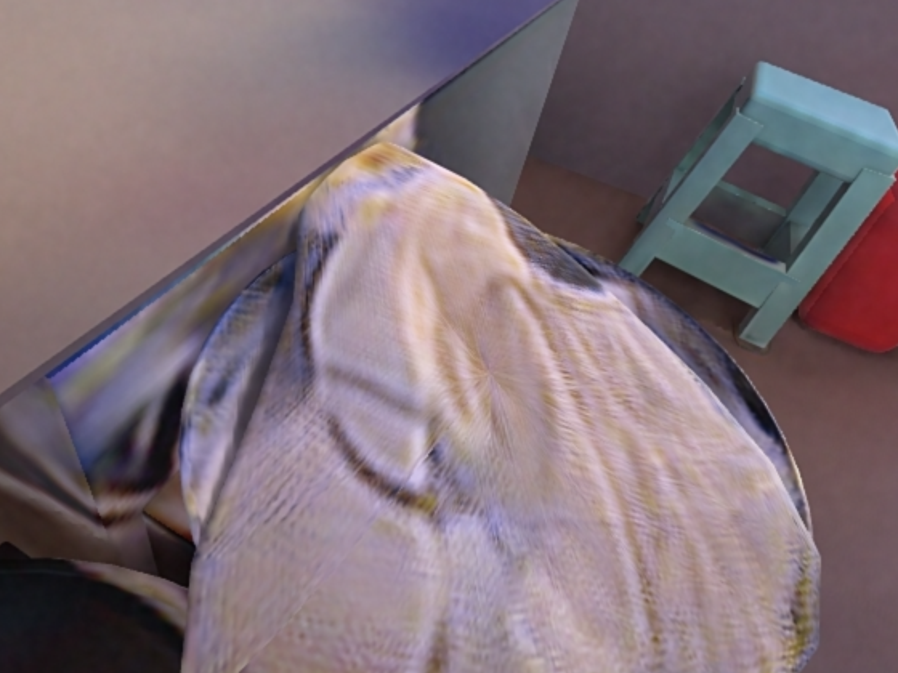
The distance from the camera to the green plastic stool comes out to 104.2 cm.
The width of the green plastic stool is 40.6 cm.
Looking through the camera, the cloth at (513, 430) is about 20.9 cm away.
